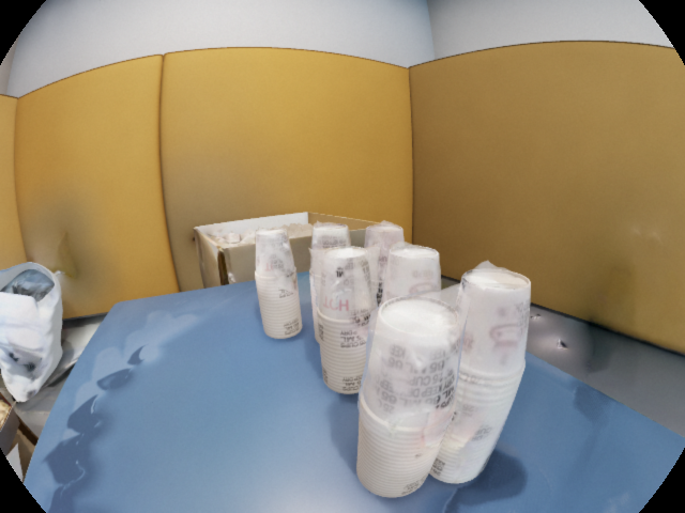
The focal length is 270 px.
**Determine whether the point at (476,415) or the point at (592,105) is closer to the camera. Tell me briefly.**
I'd say the point at (476,415).

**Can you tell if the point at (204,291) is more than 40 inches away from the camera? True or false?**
false

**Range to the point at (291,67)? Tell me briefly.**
Roughly 36.3 inches from the viewpoint.

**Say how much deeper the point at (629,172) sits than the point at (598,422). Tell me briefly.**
The point at (629,172) is farther by 14.2 inches.

